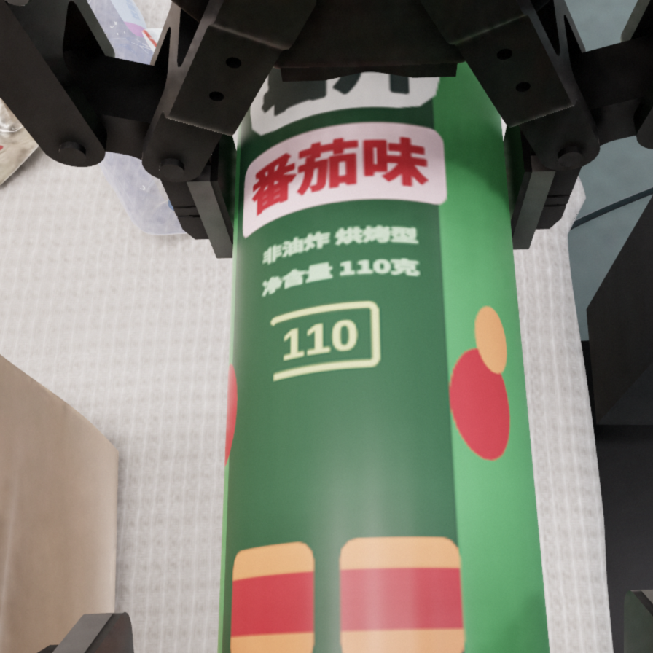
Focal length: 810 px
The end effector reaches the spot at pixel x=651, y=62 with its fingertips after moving 0.053 meters right, 0.106 meters up and 0.024 meters forward.
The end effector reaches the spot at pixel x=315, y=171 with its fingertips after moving 0.013 meters left, 0.086 meters up and 0.031 meters forward.
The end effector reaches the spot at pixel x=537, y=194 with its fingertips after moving 0.036 meters right, 0.083 meters up and 0.044 meters forward.
